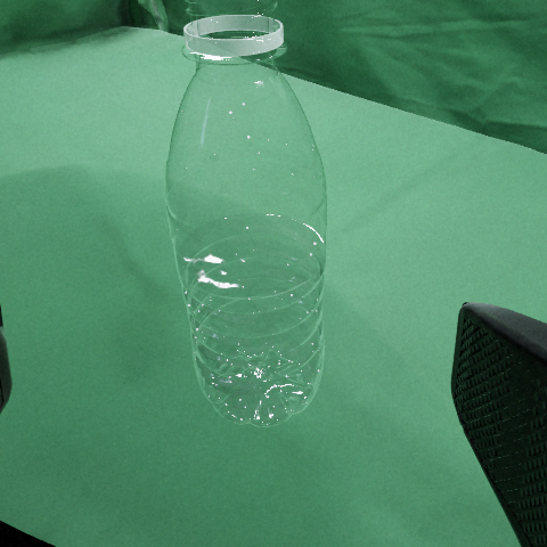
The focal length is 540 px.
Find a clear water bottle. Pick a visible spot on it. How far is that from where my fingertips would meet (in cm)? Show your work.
Where the fingertips would meet: pixel (240, 350), depth ≈ 10.8 cm
Clear water bottle: pixel (228, 270), depth ≈ 18.6 cm
Forward = object depth − fingertip depth = 18.6 − 10.8 = 7.8 cm
Right of the fingertips ≈ -1.3 cm
Down from the fingertips ≈ -1.6 cm
Distance = √(forward² + right² + down²) = √(7.8² + (-1.3)² + (-1.6)²) = 8.1 cm
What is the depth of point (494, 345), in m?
0.09
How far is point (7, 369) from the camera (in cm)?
10.9
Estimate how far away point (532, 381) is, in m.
0.08
